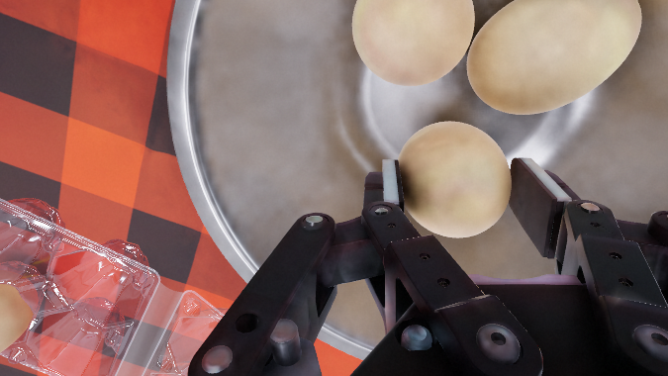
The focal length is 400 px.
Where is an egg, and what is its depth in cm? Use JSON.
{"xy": [458, 162], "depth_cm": 14.2}
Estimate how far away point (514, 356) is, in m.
0.06
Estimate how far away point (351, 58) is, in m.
0.18
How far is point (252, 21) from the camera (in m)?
0.13
